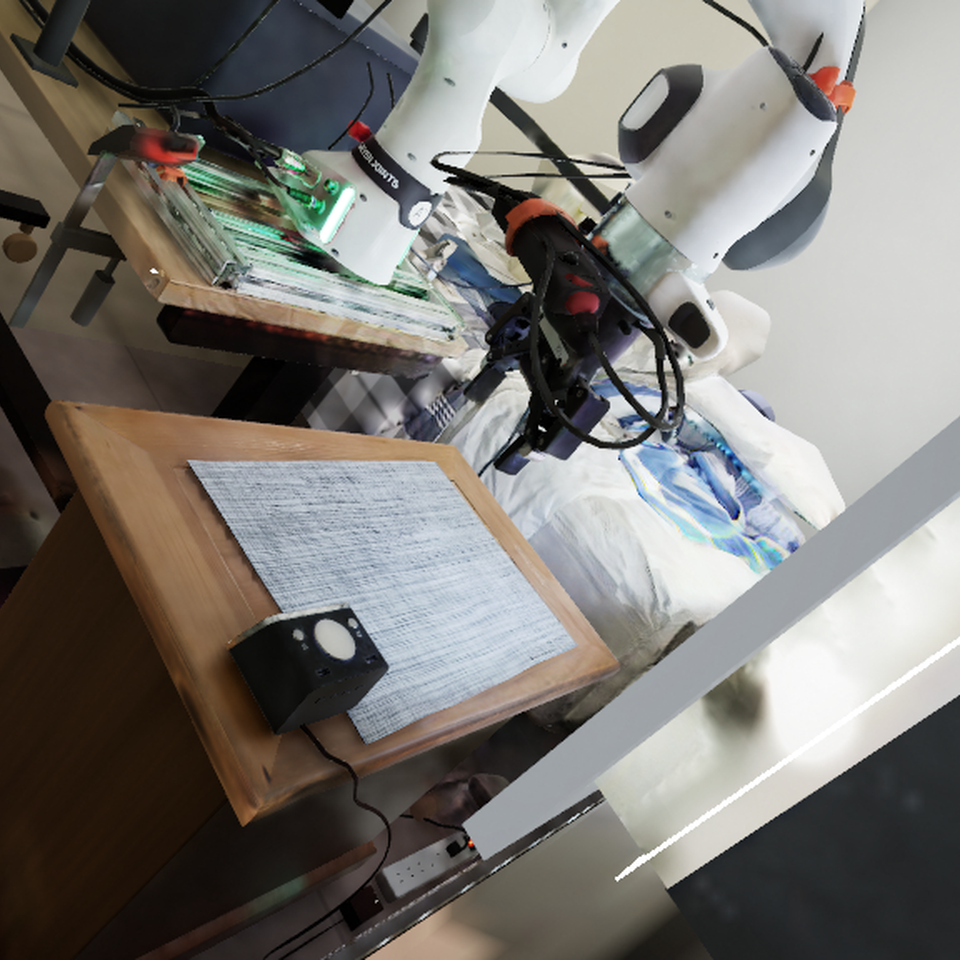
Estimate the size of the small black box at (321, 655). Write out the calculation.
Actual size ≈ 10.7 cm
Opposite edges: (251, 694), (366, 631)
Apparent size = √((366 − 251)² + (694 − 631)²) = 131 px
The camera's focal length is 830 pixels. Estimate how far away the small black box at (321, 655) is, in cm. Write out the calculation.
Distance from the camera = focal length × actual size ÷ apparent size = 830 × 10.7 ÷ 131 = 67.8 cm
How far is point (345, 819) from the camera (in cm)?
105.6
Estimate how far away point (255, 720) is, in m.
0.647
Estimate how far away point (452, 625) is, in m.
0.922
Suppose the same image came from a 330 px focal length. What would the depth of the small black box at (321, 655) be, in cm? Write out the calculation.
Distance from the camera = focal length × actual size ÷ apparent size = 330 × 10.7 ÷ 131 = 27.0 cm
